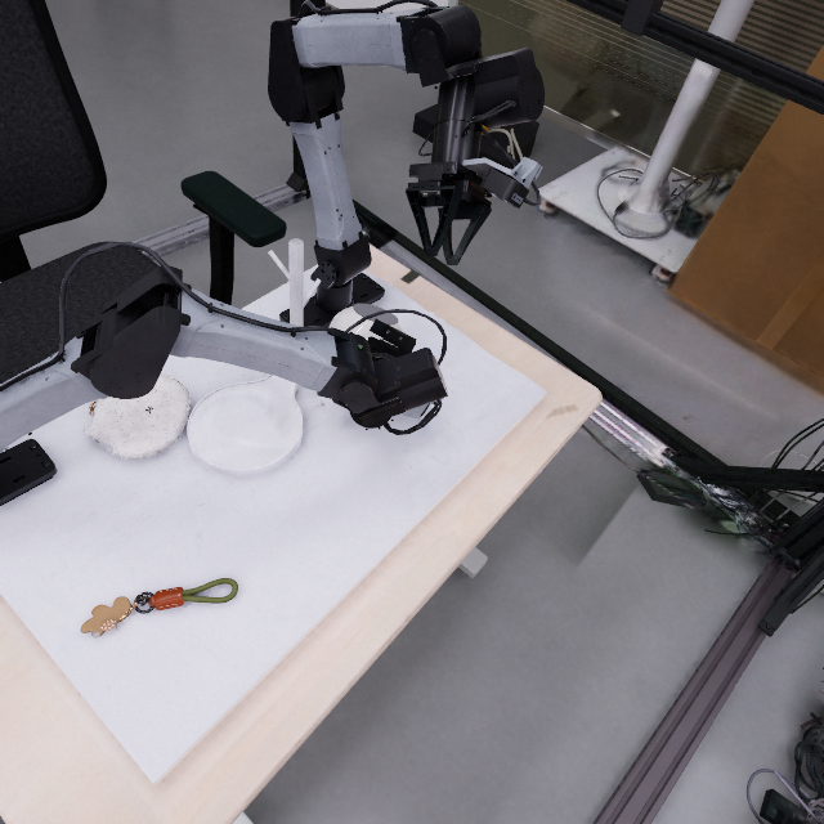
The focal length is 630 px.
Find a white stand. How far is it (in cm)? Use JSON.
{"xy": [273, 422], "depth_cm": 95.9}
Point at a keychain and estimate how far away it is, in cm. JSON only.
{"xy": [175, 596], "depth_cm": 77.2}
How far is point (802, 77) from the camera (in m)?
1.19
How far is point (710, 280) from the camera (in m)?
2.24
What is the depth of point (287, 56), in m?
0.82
